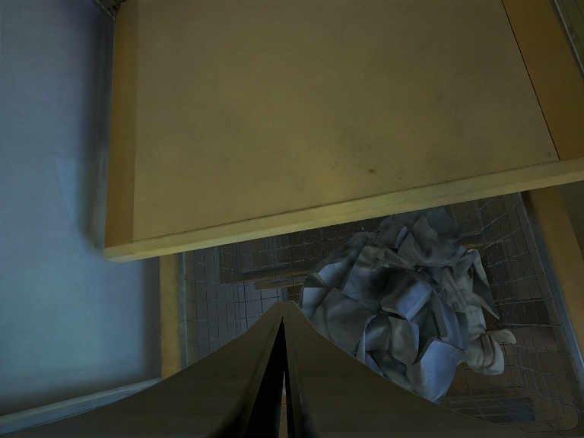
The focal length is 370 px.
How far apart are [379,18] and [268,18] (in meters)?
0.16

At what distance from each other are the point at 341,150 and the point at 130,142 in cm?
31.2

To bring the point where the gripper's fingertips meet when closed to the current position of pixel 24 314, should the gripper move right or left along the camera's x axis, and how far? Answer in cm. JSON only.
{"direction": "left", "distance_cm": 30.5}

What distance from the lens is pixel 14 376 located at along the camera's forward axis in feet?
1.31

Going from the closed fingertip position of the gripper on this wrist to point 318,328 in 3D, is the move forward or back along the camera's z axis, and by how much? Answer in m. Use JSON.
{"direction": "forward", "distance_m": 0.410}

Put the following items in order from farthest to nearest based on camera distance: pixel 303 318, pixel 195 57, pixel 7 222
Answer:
pixel 195 57 > pixel 7 222 > pixel 303 318

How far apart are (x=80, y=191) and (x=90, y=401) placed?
0.28m

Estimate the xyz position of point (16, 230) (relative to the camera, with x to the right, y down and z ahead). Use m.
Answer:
(-0.324, 0.013, 0.433)

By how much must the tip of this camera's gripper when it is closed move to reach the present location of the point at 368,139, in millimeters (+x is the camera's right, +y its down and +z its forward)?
(94, -123, 328)

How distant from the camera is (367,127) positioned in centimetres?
44.3

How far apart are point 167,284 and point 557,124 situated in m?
0.57

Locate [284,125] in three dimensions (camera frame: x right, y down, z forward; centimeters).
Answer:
(-0.9, -12.1, 47.5)

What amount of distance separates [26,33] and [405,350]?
2.172ft

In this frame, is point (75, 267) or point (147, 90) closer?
point (75, 267)

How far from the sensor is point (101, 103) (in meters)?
0.62

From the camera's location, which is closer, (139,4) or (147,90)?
(147,90)

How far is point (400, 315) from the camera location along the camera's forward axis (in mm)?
507

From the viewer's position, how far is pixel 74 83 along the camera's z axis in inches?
22.32

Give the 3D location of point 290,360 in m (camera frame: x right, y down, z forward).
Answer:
(0.000, 0.022, 0.056)

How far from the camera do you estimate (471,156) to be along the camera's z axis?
401 millimetres

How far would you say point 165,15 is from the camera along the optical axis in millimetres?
590

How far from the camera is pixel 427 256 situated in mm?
520

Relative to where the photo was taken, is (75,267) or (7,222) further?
(75,267)

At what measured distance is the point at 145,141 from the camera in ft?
1.74

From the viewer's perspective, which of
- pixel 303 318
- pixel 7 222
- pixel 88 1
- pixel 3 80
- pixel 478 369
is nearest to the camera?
pixel 303 318

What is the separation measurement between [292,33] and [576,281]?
19.27 inches

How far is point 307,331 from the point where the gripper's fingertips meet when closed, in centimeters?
4.0
